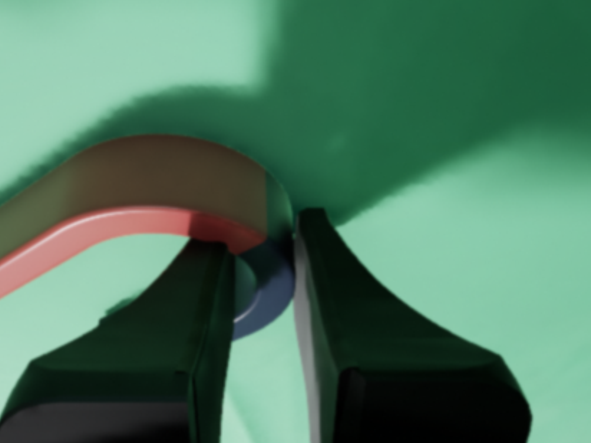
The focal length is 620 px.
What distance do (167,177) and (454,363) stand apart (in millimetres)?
65

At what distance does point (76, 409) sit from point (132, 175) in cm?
5.6

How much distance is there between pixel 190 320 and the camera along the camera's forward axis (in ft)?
0.311

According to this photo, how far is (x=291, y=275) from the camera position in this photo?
0.442 ft

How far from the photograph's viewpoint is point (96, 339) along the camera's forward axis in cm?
8.7

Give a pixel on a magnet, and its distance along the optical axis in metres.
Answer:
[42, 217], 0.123 metres

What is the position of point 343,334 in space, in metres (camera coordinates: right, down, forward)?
(0.007, 0.016, 0.090)

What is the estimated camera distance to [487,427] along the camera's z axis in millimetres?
81

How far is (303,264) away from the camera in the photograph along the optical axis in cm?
12.7

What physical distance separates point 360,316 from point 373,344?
11 millimetres

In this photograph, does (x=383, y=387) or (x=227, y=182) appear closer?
(x=383, y=387)

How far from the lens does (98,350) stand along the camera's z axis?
0.273 ft

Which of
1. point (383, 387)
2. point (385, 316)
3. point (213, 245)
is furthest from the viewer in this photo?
point (213, 245)

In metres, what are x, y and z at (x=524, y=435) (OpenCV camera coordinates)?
(0.029, 0.027, 0.082)

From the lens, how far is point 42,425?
7.3 centimetres

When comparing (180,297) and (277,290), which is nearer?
(180,297)

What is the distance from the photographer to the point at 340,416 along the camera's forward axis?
0.269ft
